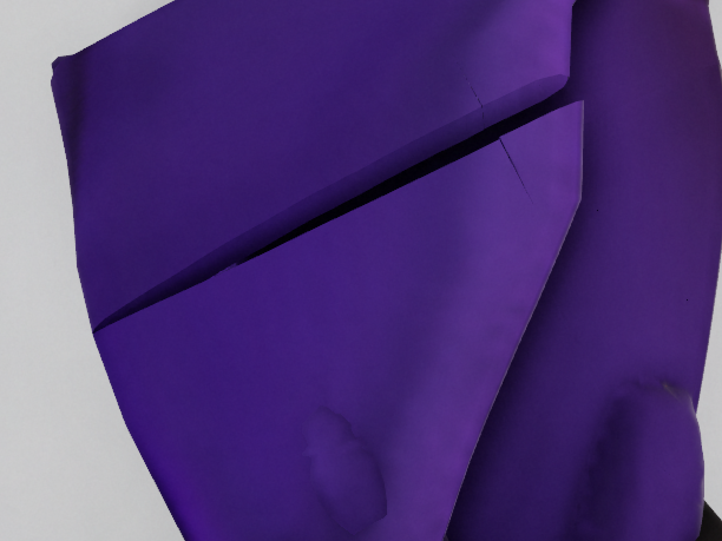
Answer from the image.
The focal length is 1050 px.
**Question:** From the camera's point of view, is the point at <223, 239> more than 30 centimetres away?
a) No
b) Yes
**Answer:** a)

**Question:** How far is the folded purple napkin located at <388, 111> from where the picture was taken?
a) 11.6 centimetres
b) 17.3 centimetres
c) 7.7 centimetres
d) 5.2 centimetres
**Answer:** a)

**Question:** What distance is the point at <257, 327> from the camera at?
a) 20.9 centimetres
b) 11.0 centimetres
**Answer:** b)

